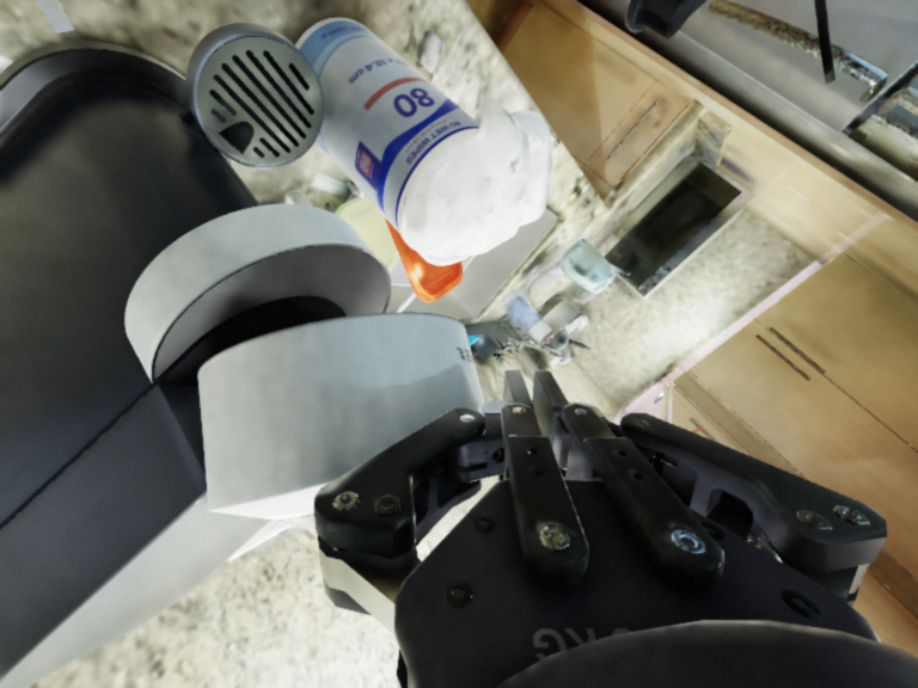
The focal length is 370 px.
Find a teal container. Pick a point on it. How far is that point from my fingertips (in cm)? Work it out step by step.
Where the fingertips would meet: at (526, 389), depth ≈ 17.0 cm
Teal container: at (586, 269), depth ≈ 121.9 cm
Forward = object depth − fingertip depth = 121.9 − 17.0 = 104.9 cm
Right of the fingertips ≈ 39.4 cm
Down from the fingertips ≈ -27.0 cm
Distance = √(forward² + right² + down²) = √(104.9² + 39.4² + (-27.0)²) = 115.3 cm
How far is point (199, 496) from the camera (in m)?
0.157
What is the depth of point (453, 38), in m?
0.399
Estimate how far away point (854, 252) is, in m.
1.139
